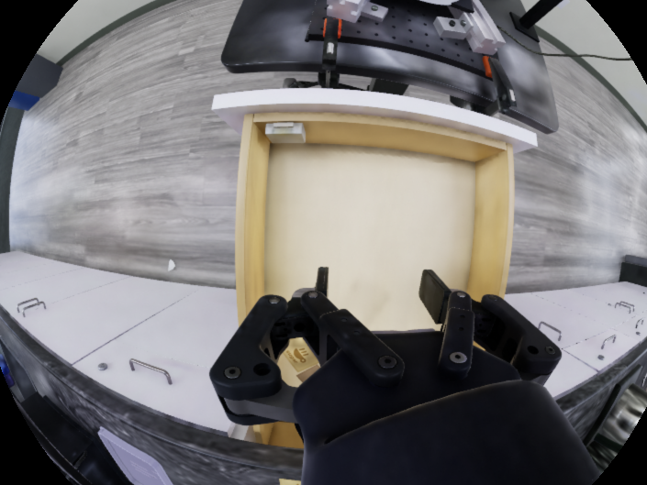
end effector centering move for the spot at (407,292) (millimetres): 79 to the right, 97 down
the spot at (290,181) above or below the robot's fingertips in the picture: above
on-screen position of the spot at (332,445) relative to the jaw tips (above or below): below
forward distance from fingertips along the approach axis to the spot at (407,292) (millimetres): 146
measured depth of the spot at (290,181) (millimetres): 321
